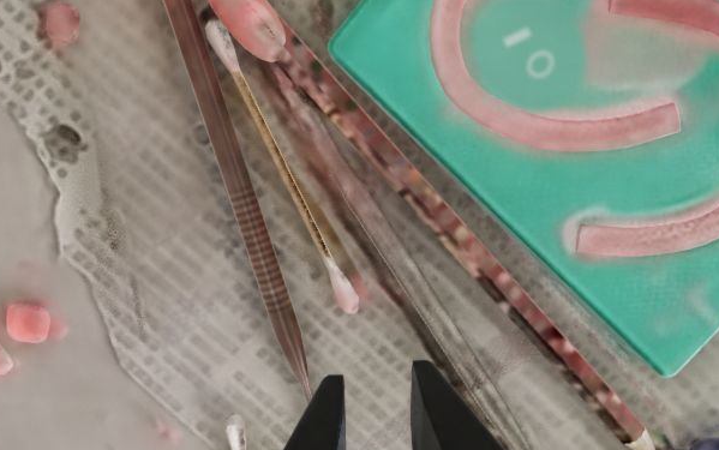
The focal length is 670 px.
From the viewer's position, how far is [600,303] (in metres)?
0.143

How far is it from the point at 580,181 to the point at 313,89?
0.061 m

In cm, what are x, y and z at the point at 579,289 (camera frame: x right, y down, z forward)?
(4.7, 1.4, 14.2)

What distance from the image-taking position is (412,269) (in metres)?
0.158

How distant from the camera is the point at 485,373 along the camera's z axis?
0.163 m

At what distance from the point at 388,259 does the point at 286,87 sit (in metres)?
0.046

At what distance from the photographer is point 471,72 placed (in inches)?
5.31

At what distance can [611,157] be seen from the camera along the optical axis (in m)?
0.138

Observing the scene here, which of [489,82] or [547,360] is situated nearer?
[489,82]

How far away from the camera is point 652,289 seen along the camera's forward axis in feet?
0.467

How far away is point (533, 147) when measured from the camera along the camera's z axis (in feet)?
0.451

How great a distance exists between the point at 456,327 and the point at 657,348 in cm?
4.4

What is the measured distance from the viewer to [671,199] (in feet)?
0.457

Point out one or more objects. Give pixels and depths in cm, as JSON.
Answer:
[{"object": "cotton swab", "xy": [215, 33], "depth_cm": 14.8}, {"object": "fine carver", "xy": [270, 275], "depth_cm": 15.6}, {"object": "pencil", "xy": [437, 215], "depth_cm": 15.2}, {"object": "pink wax chip", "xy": [37, 325], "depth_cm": 16.1}]

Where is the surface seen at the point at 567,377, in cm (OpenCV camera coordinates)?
(5.0, 3.7, 16.0)

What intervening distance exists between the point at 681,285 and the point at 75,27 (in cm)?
14.5

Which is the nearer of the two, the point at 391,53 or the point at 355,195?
the point at 391,53
